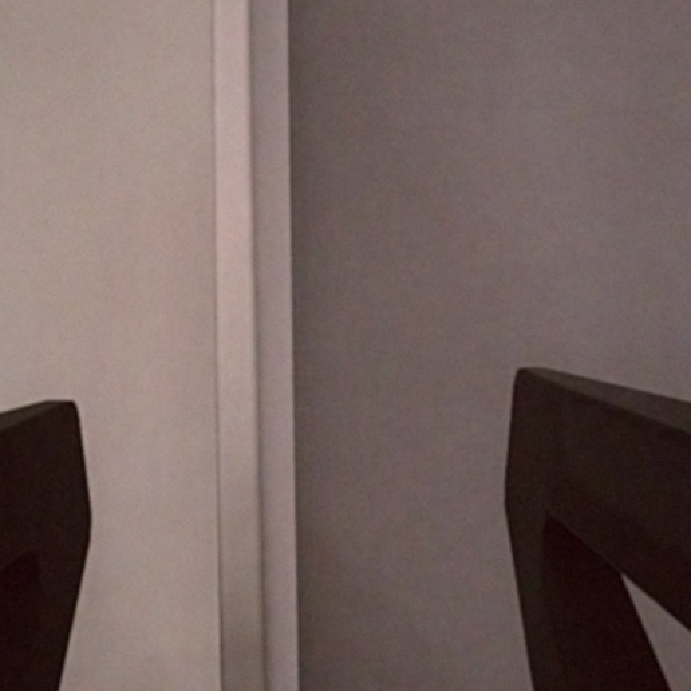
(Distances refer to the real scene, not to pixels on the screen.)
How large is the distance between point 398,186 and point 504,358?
0.04 metres

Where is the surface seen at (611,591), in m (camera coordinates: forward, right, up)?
(0.070, 0.020, -0.018)

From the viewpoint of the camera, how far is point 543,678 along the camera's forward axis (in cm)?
7.1

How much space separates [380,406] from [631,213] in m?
0.05

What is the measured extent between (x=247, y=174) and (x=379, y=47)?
11.2 cm

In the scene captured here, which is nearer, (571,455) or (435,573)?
(571,455)

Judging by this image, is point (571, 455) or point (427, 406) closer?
point (571, 455)

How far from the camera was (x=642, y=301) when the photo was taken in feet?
0.51

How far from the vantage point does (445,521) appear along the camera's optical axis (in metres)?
0.15

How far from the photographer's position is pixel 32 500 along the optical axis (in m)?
0.07

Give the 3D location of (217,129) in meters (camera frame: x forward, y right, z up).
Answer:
(0.062, -0.009, 0.015)

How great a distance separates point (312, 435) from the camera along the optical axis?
0.15 meters

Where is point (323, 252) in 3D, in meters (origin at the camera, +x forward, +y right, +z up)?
(0.158, -0.004, 0.016)

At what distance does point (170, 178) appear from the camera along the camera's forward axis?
6.26 inches

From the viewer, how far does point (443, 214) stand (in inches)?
6.25

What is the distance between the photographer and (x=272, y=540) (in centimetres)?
8.2

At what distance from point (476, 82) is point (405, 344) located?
49 millimetres

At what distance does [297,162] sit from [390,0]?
0.04 m

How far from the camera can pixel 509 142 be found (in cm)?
16.1

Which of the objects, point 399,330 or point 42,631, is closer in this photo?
point 42,631

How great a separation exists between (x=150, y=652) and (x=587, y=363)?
0.277 ft
